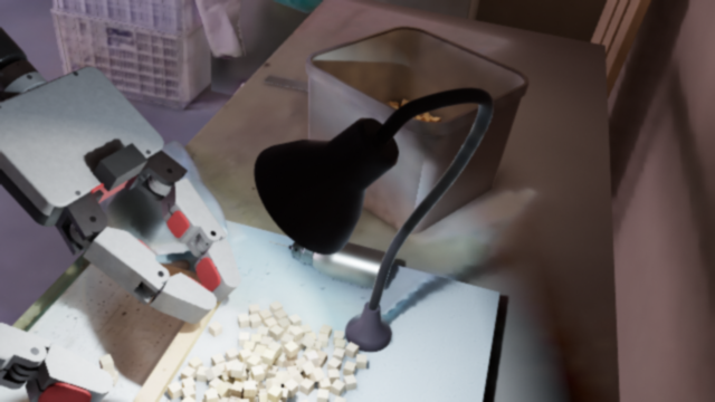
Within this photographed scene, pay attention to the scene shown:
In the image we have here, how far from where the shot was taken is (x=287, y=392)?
65.1 cm

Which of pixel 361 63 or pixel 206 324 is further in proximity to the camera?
pixel 361 63

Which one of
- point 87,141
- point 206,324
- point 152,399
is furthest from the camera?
point 206,324

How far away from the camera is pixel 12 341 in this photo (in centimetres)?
48.9

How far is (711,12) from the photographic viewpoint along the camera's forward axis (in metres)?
1.338

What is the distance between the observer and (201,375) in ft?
2.196

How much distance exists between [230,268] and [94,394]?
0.220 meters

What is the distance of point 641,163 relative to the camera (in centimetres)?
162.2

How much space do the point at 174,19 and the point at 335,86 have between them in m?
1.766

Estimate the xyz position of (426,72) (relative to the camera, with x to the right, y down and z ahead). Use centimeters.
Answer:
(10.0, -18.8, 106.2)

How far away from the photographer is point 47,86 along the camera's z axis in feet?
2.270

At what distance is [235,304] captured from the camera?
0.763 m

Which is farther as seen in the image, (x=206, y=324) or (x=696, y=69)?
(x=696, y=69)

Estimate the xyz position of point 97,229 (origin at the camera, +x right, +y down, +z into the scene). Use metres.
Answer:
(-0.231, 0.025, 0.647)

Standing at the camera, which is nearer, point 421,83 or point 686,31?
point 421,83

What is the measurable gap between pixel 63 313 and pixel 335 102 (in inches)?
15.66

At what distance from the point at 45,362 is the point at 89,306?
0.824ft

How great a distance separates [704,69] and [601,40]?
581 millimetres

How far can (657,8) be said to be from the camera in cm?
188.1

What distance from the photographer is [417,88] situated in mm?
1084

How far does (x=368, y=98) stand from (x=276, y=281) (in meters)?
0.239

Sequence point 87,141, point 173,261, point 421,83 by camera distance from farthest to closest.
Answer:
point 421,83 → point 173,261 → point 87,141

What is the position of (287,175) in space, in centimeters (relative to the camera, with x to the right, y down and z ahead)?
(-4.5, -1.6, 47.1)
